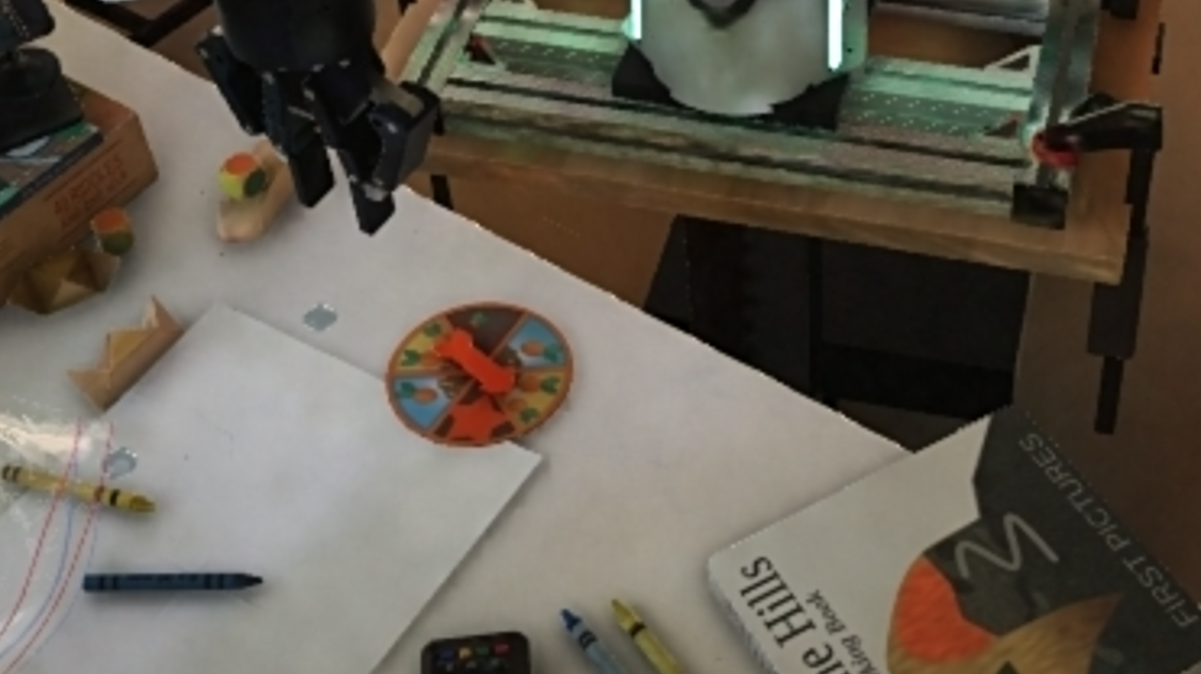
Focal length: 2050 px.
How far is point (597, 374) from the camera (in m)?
1.069
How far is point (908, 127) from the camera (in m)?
1.533
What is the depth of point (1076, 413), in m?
2.386
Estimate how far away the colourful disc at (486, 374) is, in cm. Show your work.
Physical size ≈ 9.8 cm
Opposite edges: (385, 374), (572, 374)
Size in the image = 572 − 385 = 187 px
Distance = focal length × physical size / size in the image = 2050 × 9.8 / 187 = 107.4 cm
